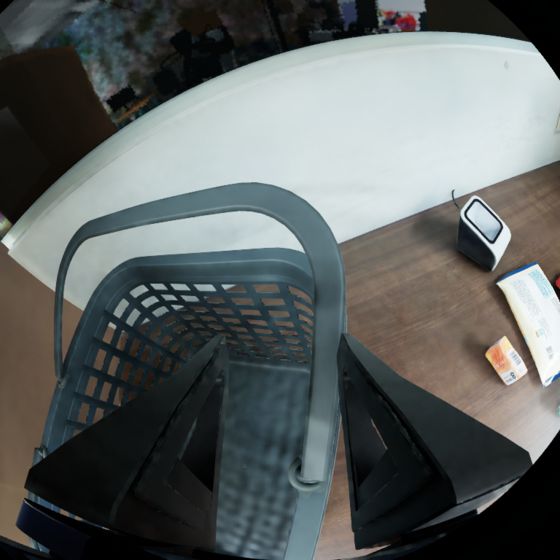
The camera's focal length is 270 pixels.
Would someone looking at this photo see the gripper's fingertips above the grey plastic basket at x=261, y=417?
Yes.

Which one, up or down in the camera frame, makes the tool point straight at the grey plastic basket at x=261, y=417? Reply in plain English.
To be aimed dead at the grey plastic basket, I should move in my camera view down.

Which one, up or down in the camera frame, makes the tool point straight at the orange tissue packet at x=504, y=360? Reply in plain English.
To be aimed dead at the orange tissue packet at x=504, y=360, I should move in my camera view down.

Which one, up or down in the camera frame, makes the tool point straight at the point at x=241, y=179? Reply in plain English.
To be aimed dead at the point at x=241, y=179, I should move in my camera view up.

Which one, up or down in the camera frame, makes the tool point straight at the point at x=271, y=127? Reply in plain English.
To be aimed dead at the point at x=271, y=127, I should move in my camera view up.

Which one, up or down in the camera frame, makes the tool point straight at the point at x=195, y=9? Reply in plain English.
To be aimed dead at the point at x=195, y=9, I should move in my camera view up.

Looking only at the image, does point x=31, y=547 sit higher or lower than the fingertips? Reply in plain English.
In the image, point x=31, y=547 appears lower than the fingertips.

